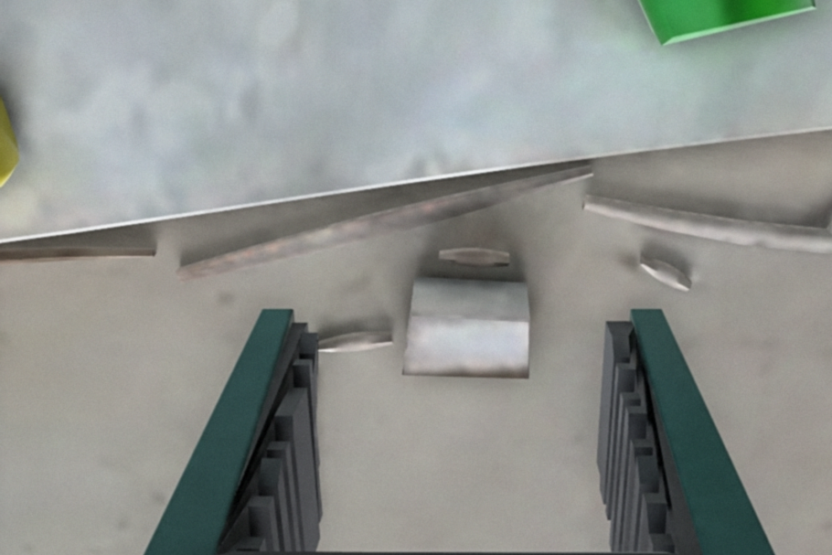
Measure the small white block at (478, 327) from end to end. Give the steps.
True size ≈ 1.7 cm
Edge pixels: (407, 326), (530, 329)
Size in the image = sqrt((530 - 407)^2 + (329 - 326)^2) = 123 px
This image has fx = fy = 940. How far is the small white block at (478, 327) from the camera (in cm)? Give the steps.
Depth = focal length * true size / size in the image = 940 * 1.7 / 123 = 13.0 cm
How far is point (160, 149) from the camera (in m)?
0.117
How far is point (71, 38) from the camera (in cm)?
11.2
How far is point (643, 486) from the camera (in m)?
0.094
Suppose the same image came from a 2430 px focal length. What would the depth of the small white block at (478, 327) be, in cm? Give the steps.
Depth = focal length * true size / size in the image = 2430 * 1.7 / 123 = 33.6 cm
